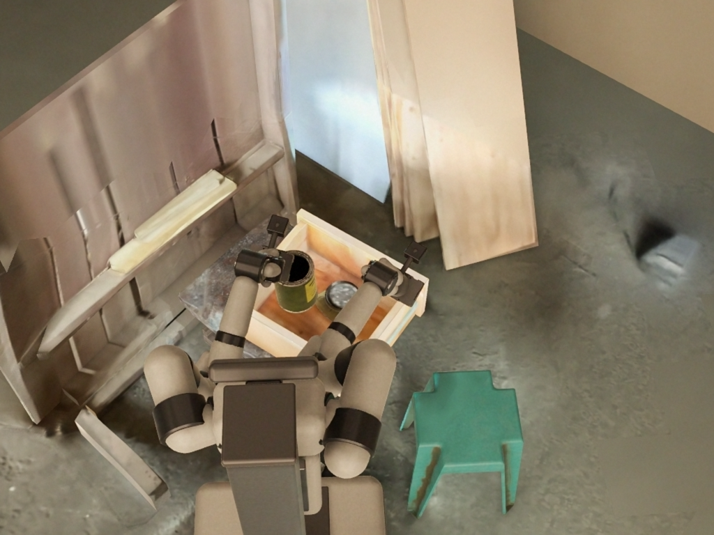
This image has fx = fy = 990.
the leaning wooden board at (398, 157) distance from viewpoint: 2.99 meters.
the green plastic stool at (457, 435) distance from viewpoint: 2.43 meters.
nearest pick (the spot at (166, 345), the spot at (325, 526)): The spot at (166, 345).
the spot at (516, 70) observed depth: 2.86 meters.
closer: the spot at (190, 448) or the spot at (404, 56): The spot at (190, 448).
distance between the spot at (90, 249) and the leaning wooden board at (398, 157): 0.97 meters.
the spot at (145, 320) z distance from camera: 2.86 meters.
